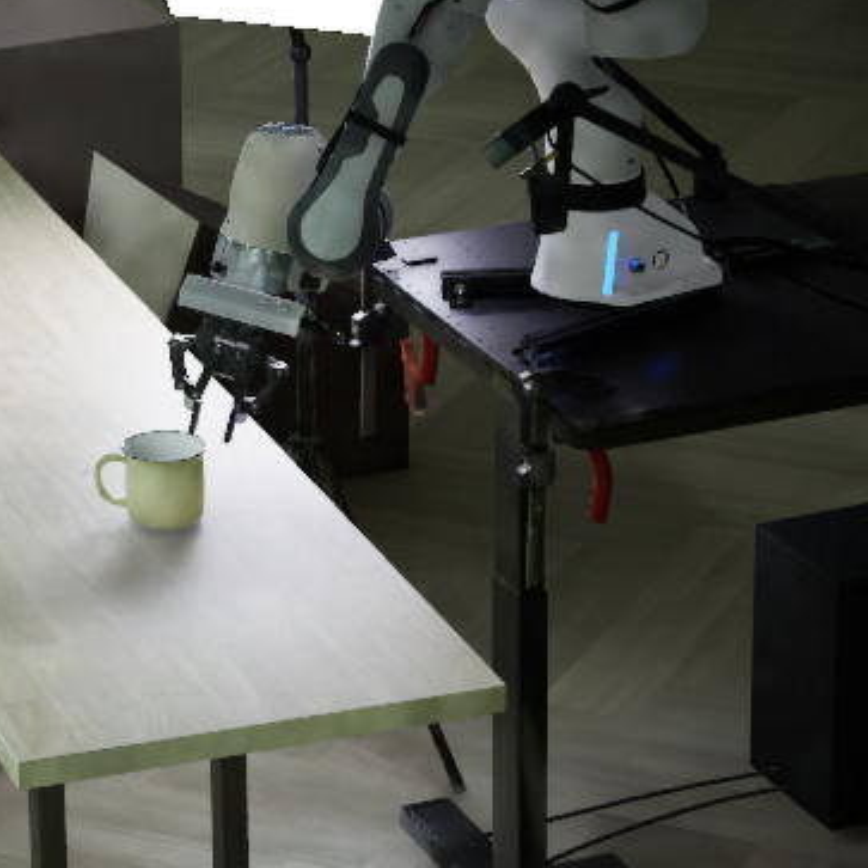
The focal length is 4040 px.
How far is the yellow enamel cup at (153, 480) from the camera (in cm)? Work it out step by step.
Physical span: about 12.4 cm
Edge pixels: (96, 480), (205, 480)
Span in pixels = 205 - 96 = 109 px
Depth = focal length * physical span / span in pixels = 4040 * 12.4 / 109 = 459.6 cm
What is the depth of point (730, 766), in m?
5.47
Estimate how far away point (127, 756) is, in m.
3.96
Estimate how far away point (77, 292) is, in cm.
520.6
